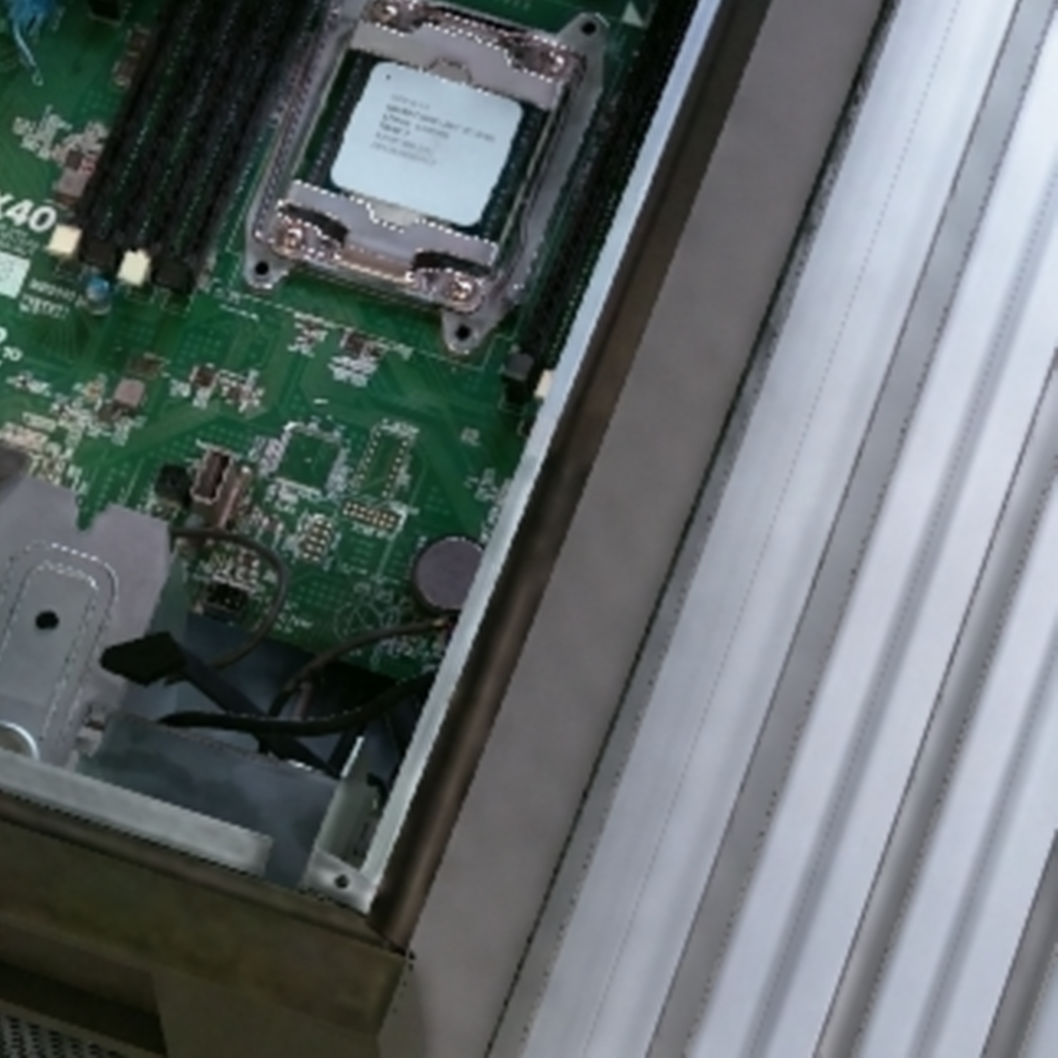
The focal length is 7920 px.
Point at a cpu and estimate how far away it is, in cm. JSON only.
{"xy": [397, 145], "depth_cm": 209.1}
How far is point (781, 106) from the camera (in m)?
2.004
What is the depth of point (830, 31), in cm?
204.5
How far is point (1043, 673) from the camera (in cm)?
204.6
